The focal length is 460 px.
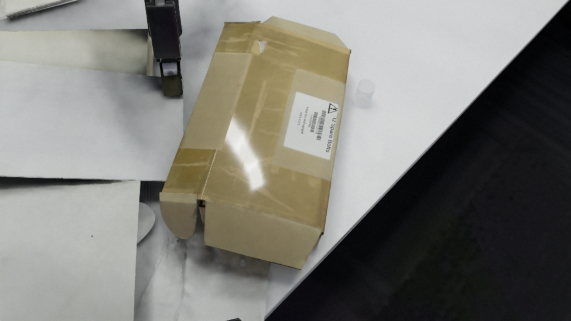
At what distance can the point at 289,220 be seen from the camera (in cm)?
43.0

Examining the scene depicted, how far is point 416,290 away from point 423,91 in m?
0.76

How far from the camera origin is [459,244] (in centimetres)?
128.1

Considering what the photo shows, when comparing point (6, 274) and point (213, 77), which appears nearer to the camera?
point (6, 274)

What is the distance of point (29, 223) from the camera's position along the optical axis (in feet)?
1.37

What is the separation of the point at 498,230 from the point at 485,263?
11.8 cm

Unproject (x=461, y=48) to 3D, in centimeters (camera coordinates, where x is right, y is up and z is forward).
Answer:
(25.0, 15.9, 65.2)

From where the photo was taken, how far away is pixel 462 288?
1215 millimetres

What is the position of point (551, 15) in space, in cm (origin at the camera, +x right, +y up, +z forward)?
(41.1, 22.4, 70.7)

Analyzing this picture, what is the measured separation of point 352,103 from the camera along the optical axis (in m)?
0.58

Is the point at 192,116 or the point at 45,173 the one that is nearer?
the point at 45,173

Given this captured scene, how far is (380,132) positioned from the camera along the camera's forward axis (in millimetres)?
562

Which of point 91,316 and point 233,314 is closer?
point 91,316

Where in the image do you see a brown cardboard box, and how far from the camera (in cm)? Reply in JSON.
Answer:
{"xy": [290, 127], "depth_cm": 48.5}

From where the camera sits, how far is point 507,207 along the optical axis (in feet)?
4.45

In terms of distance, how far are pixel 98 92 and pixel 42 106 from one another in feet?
0.19

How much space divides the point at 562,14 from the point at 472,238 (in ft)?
3.12

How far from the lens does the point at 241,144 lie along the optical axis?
46.1cm
